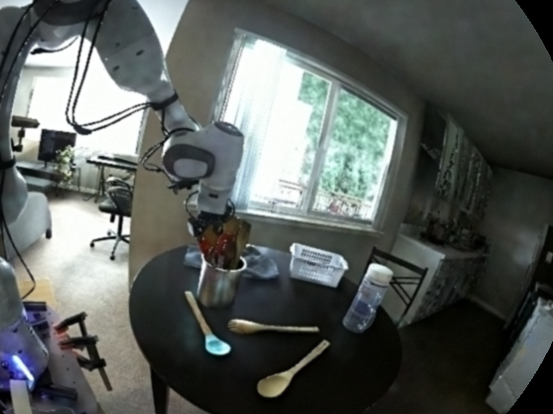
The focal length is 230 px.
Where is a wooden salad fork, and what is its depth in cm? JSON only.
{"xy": [253, 327], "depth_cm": 61.1}
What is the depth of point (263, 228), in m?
1.63
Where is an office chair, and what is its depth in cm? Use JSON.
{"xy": [112, 205], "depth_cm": 191.5}
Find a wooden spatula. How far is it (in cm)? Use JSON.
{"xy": [240, 239], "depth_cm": 74.4}
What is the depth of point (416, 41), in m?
1.05
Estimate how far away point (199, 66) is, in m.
1.23
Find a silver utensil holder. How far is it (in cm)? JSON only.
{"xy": [216, 291], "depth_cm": 64.9}
